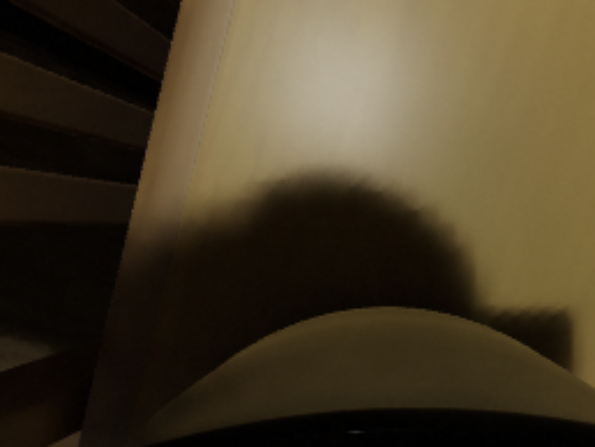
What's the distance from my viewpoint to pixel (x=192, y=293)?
From the viewpoint of this photo, pixel (x=192, y=293) is 21.4 centimetres away.
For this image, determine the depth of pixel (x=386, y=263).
From the lens, pixel (x=386, y=263) is about 19.7 centimetres away.
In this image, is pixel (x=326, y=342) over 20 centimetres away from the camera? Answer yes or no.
no
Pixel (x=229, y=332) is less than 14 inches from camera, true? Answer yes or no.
yes
